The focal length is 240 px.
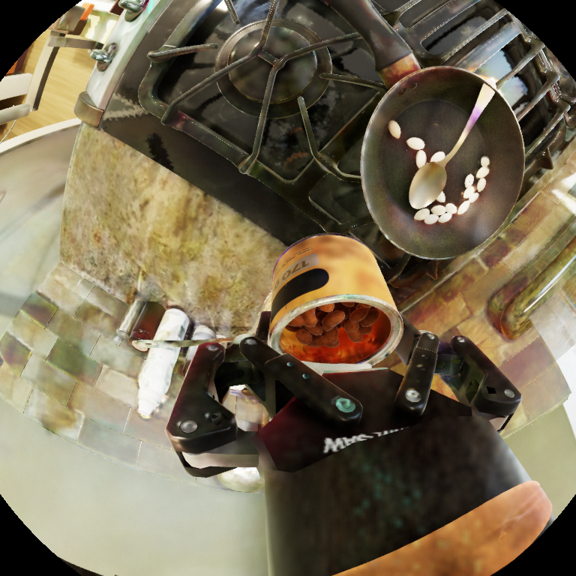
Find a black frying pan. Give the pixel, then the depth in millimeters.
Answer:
(423, 114), 168 millimeters

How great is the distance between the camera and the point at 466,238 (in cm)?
22.9

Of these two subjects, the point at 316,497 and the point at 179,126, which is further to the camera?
the point at 179,126

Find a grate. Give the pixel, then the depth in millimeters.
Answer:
(325, 160), 215 millimeters

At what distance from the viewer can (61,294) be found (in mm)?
319

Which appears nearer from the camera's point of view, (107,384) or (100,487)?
(100,487)

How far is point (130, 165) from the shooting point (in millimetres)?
251

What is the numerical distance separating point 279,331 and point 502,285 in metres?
0.374

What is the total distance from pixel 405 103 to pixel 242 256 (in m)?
0.289

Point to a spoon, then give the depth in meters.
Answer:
(427, 174), 0.204 meters

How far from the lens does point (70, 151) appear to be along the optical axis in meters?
0.506

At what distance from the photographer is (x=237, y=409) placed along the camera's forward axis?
44.9cm

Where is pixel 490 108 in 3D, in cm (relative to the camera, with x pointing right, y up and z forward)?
(20.1, 17.9, 13.4)

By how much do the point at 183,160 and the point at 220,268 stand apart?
172 millimetres

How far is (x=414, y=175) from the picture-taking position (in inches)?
8.33

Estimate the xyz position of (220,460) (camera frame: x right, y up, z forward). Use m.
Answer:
(-0.023, -0.058, 0.065)

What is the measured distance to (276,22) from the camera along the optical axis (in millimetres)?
145

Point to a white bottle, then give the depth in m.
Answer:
(165, 363), 0.344 m

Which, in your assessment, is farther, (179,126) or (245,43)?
(179,126)

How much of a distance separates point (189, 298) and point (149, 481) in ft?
1.084

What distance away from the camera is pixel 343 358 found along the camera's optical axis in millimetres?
179
